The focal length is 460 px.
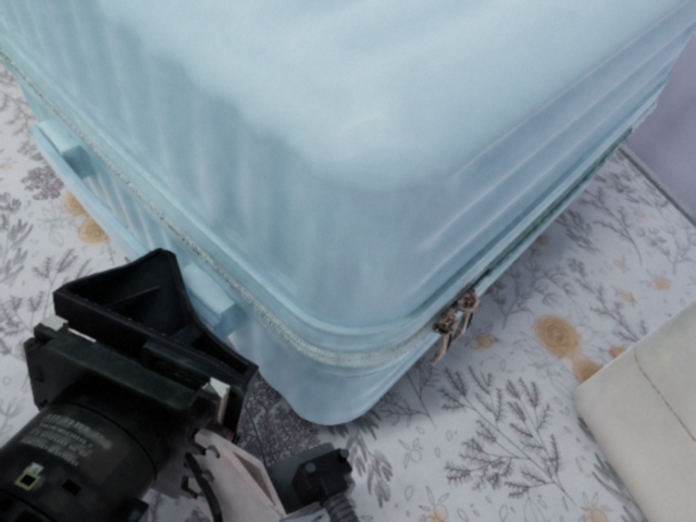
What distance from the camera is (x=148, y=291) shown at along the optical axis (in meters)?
0.243

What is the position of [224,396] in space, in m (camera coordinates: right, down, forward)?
(-0.051, 0.056, 0.187)

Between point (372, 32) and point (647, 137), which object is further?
point (647, 137)

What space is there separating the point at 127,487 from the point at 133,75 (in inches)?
6.73

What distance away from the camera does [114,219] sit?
0.294m

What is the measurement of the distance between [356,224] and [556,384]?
28.4 centimetres

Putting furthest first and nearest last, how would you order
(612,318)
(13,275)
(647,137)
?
(647,137) → (612,318) → (13,275)

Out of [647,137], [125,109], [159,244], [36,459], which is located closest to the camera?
[36,459]

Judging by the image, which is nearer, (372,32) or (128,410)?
(372,32)

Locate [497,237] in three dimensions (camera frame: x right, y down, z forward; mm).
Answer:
(80, -12, 242)

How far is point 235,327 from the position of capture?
28.2 cm

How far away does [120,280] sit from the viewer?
0.816 ft

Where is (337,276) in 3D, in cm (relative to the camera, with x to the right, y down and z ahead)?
(-0.4, 0.6, 17.4)

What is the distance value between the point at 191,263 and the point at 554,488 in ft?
0.929

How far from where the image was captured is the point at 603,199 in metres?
0.502

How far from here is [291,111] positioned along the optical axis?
144 millimetres

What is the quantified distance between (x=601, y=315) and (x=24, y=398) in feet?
1.497

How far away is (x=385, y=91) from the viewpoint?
0.138 meters

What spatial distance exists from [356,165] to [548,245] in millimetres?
370

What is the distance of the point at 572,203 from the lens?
19.36 inches

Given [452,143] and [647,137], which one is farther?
[647,137]

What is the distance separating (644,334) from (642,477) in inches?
5.53

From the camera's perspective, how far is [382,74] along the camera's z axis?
0.462 feet
